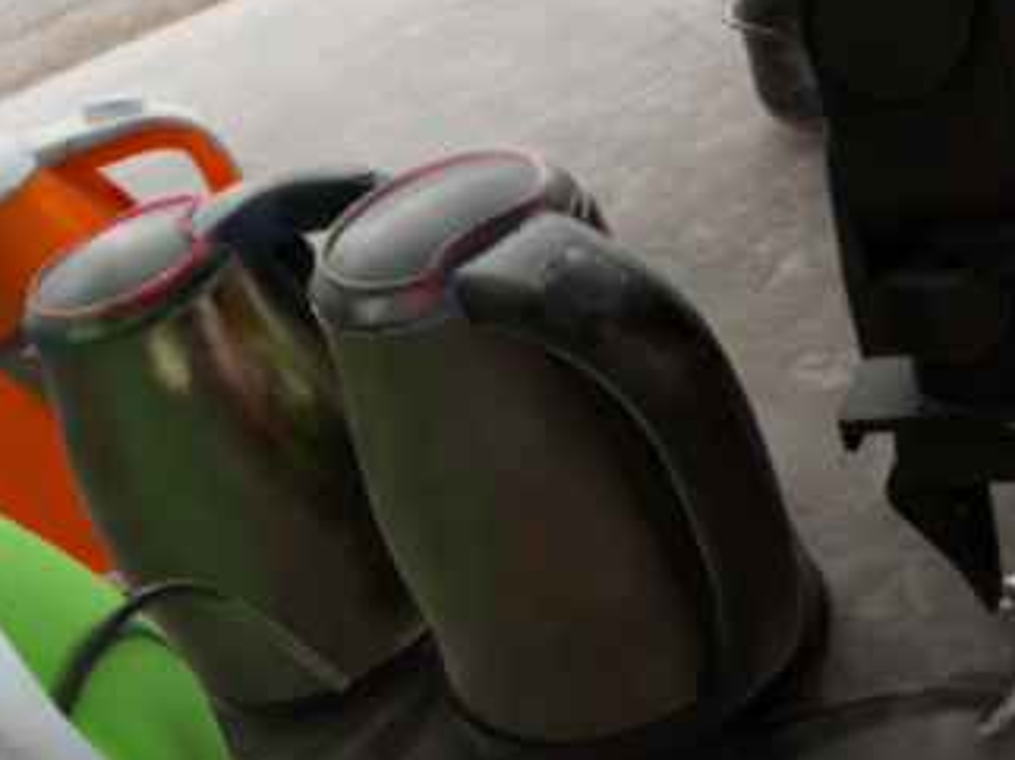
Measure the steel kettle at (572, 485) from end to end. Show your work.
Actual size ≈ 23.4 cm
Edges: (448, 155), (672, 750)
Size in the image = √((672 − 448)² + (750 − 155)²) = 636 px
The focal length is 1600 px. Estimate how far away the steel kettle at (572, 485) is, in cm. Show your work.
Depth = focal length × actual size ÷ size in the image = 1600 × 23.4 ÷ 636 = 58.9 cm
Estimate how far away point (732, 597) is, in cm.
52.3
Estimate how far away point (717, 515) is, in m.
0.495
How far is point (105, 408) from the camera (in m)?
0.638
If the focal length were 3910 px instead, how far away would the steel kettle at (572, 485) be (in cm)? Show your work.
Depth = focal length × actual size ÷ size in the image = 3910 × 23.4 ÷ 636 = 143.9 cm
